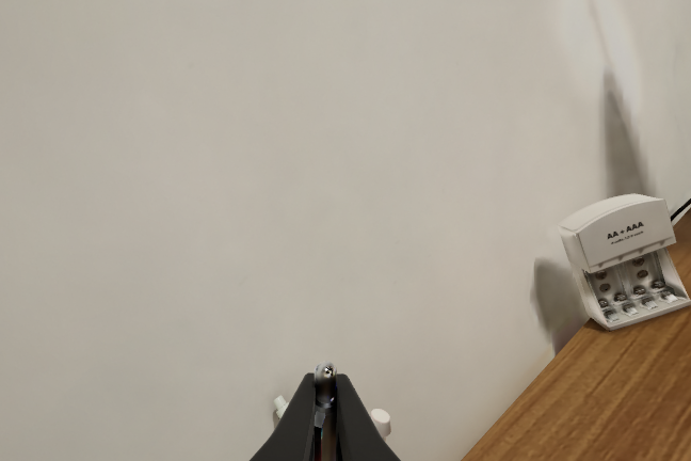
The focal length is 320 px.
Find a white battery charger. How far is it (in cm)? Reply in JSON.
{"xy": [632, 249], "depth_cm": 26.6}
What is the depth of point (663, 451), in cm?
20.1
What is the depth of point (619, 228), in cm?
26.2
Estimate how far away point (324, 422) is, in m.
0.09
